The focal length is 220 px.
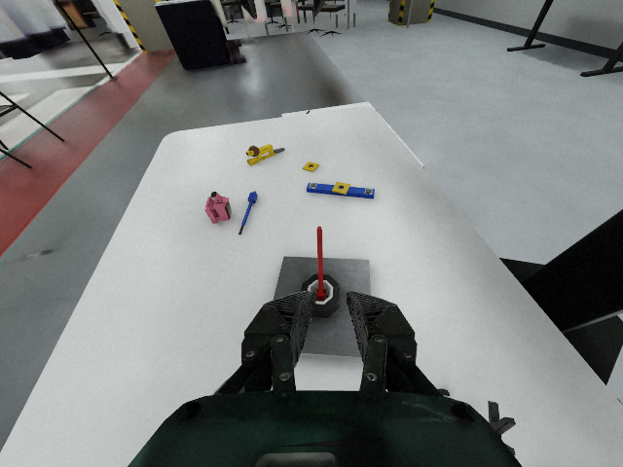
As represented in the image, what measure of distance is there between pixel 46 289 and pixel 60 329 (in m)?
0.334

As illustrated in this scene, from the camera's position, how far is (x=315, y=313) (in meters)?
0.255

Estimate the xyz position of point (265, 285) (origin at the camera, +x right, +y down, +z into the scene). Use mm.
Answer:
(-61, 73, 319)

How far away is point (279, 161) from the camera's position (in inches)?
20.23

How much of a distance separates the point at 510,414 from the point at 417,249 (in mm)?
202

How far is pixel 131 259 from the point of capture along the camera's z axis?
0.379 m

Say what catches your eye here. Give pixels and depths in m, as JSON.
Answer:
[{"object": "boar", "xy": [218, 205], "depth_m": 0.380}, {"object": "antlers", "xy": [506, 421], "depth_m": 0.118}, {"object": "lion", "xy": [250, 161], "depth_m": 0.509}, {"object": "rod", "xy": [320, 289], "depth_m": 0.265}]

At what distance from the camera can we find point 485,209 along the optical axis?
1.317m

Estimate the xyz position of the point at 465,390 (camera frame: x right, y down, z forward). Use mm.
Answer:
(162, 162, 212)

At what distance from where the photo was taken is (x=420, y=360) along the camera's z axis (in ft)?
0.769

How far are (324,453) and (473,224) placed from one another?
5.193 ft

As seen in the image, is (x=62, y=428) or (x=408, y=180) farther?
(x=408, y=180)

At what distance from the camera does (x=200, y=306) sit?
31.2 centimetres

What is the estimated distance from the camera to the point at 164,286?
0.339m

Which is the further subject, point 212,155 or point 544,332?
point 212,155

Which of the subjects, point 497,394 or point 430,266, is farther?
point 430,266

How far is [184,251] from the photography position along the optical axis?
1.234 ft

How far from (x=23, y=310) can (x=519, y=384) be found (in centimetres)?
203.5
